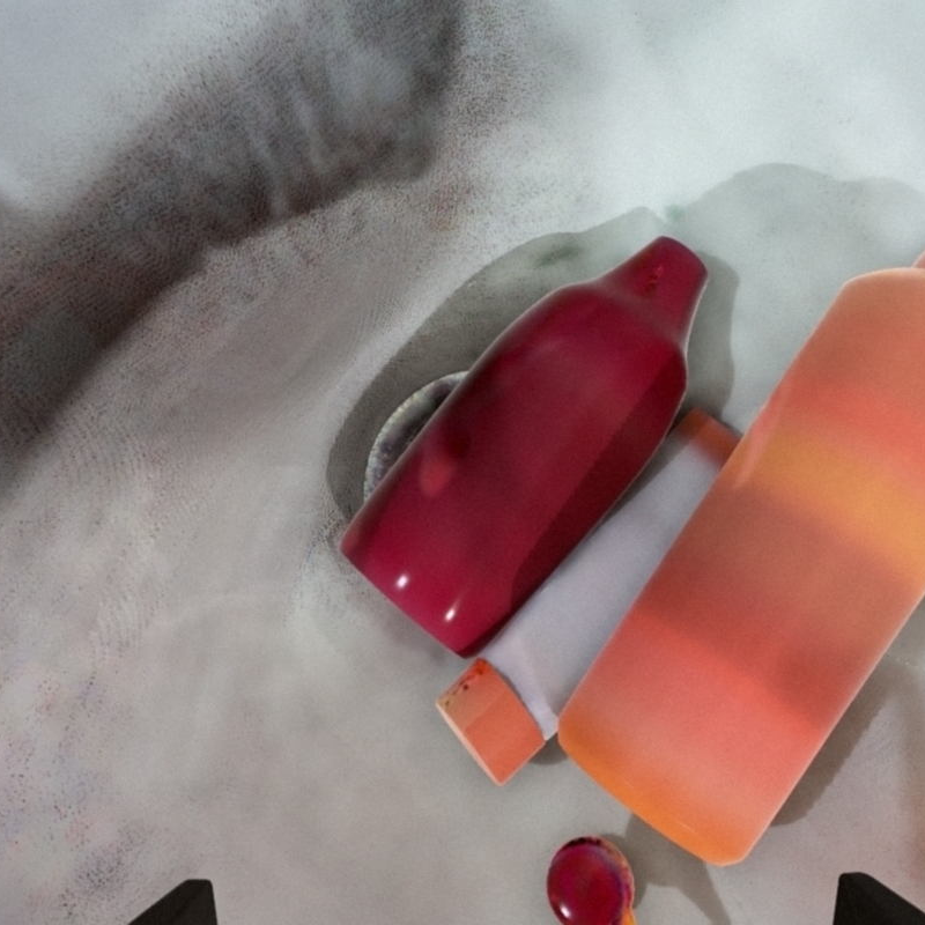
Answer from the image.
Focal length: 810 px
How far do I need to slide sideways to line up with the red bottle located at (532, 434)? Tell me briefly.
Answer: I'd say 0.8 cm right.
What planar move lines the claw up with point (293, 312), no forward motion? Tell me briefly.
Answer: You'd go 8.0 cm left and 4.8 cm up.
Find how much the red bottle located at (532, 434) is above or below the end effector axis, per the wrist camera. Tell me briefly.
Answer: Roughly 0.6 cm up.
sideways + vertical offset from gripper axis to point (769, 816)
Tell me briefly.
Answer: It's 7.6 cm right and 8.9 cm down.
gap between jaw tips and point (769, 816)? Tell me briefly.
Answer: approx 17.0 cm
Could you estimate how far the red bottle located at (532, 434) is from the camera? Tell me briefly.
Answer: 29.6 cm.
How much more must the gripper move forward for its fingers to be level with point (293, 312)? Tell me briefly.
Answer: Approx. 22.6 cm.
